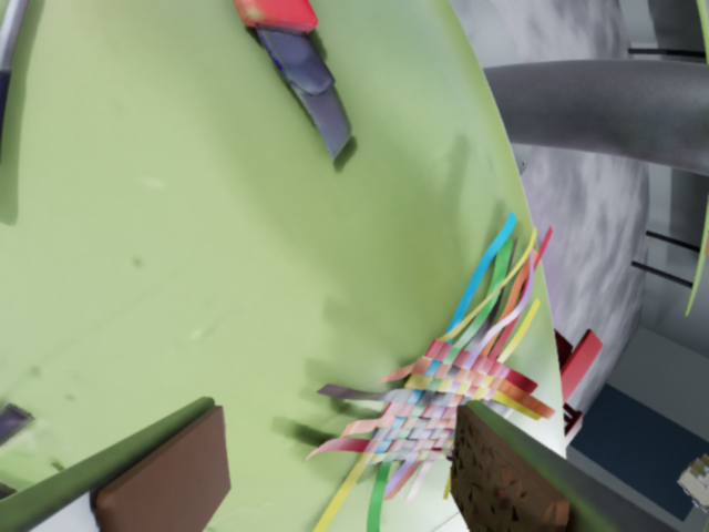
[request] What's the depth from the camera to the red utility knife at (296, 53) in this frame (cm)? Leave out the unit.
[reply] 13.9
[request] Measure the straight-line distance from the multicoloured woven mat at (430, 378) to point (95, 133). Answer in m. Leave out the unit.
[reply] 0.276
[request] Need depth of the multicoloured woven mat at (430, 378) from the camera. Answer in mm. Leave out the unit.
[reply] 267
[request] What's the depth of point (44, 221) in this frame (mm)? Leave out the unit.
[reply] 113
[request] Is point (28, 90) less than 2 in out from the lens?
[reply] No
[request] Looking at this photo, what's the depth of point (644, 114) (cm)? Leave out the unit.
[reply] 30.7
